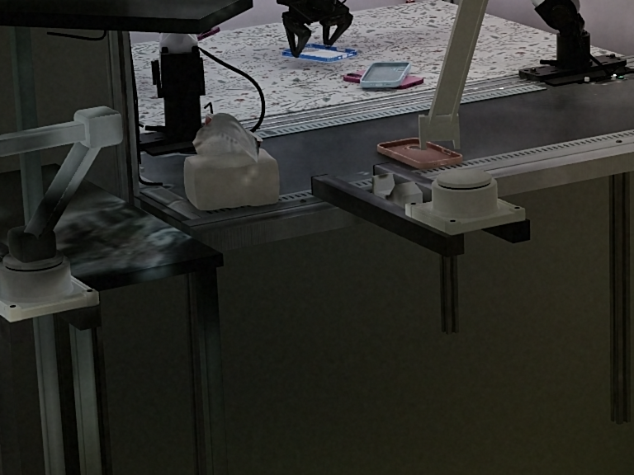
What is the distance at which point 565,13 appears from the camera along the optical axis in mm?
4325

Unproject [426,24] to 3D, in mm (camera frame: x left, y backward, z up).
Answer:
(-225, -4867, 439)

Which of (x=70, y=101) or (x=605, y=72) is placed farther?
(x=605, y=72)

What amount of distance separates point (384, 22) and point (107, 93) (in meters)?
1.309

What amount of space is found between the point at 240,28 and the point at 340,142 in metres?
0.977

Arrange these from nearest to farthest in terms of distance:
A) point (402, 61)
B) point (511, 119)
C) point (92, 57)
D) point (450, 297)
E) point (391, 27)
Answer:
point (92, 57)
point (511, 119)
point (402, 61)
point (391, 27)
point (450, 297)

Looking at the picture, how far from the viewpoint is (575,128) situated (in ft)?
13.160

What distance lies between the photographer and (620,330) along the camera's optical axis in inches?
184.75

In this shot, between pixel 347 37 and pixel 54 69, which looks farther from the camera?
pixel 347 37

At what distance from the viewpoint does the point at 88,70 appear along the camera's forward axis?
3755 millimetres

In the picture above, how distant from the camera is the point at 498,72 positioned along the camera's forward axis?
174.36 inches

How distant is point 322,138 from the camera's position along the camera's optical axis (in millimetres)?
4020

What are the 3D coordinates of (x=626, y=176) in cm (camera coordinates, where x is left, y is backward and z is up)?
(-60.2, -460.8, 12.0)

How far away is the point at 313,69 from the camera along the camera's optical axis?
4513mm

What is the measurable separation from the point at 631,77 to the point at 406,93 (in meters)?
0.416

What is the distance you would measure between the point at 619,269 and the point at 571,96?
551 millimetres

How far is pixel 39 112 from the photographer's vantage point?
400.1 cm
